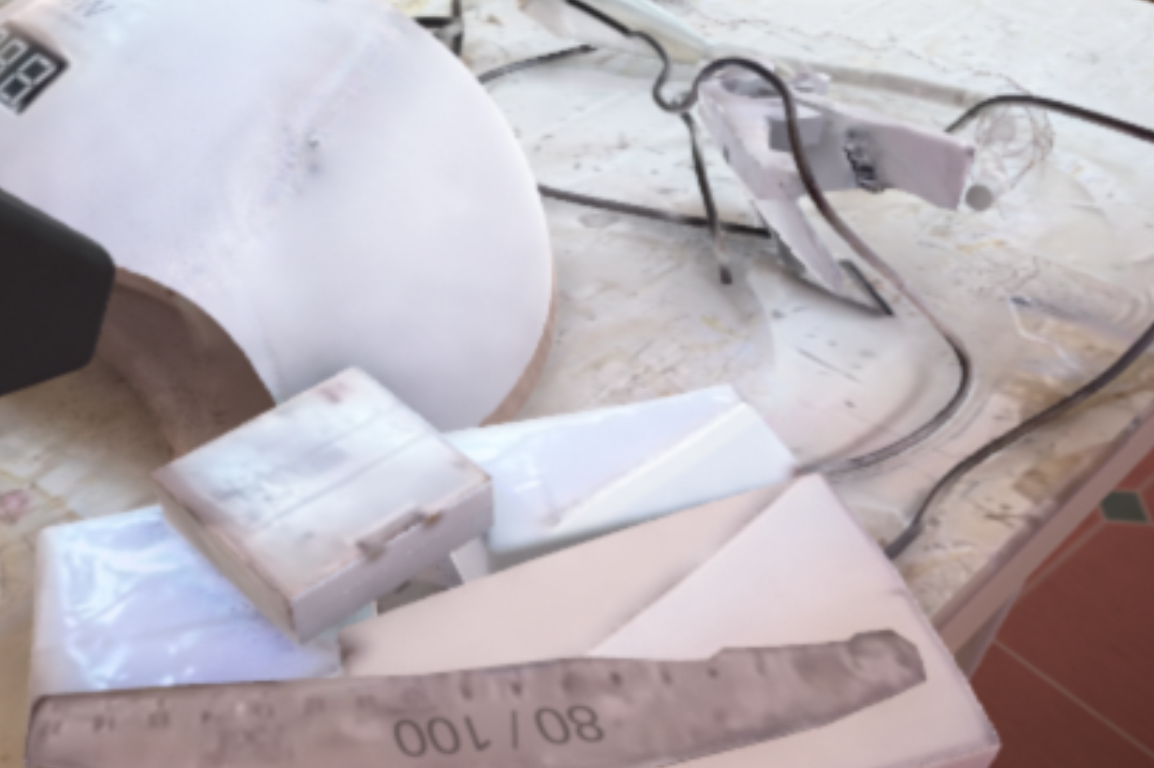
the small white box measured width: 6 cm
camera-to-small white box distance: 23 cm
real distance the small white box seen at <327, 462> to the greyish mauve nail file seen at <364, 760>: 7 cm
